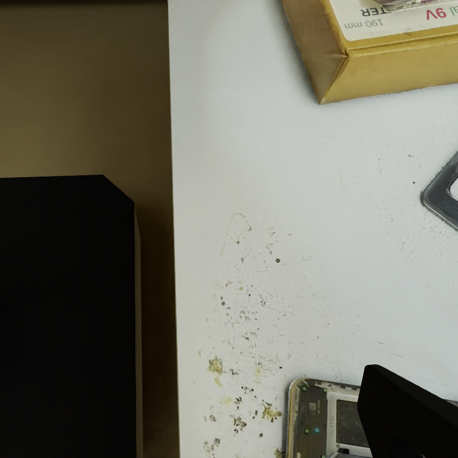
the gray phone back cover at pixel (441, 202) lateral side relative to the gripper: Right
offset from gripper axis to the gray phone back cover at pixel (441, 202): 21.1 cm right, then 3.7 cm down
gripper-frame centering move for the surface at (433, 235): 20.1 cm right, then 5.6 cm down
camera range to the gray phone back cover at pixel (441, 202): 32.4 cm
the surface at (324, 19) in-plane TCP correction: 12.5 cm right, then 8.6 cm up
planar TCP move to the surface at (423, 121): 21.5 cm right, then 1.3 cm up
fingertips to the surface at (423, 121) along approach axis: 27.2 cm
